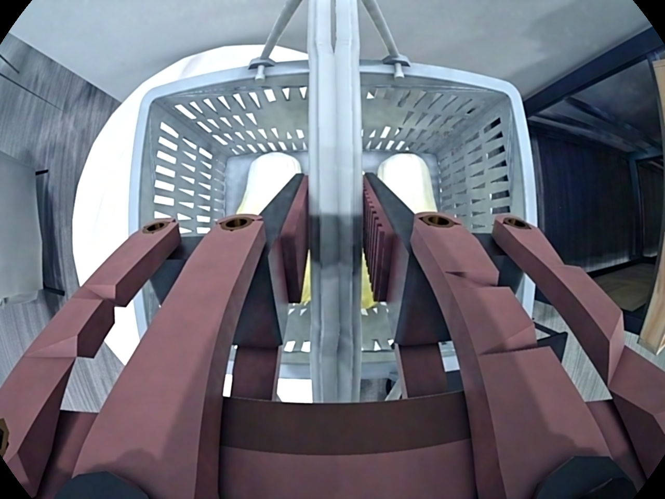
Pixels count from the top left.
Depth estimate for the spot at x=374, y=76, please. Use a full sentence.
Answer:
From the lens, the spot at x=374, y=76 is about 0.201 metres away.
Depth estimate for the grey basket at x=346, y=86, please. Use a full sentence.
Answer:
From the lens, the grey basket at x=346, y=86 is about 0.078 metres away.
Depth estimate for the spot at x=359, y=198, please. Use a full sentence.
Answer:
From the lens, the spot at x=359, y=198 is about 0.082 metres away.
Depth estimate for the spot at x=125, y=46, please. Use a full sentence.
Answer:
From the lens, the spot at x=125, y=46 is about 0.321 metres away.
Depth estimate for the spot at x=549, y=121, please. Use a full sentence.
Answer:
From the lens, the spot at x=549, y=121 is about 0.765 metres away.
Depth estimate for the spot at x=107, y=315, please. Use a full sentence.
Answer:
From the lens, the spot at x=107, y=315 is about 0.026 metres away.
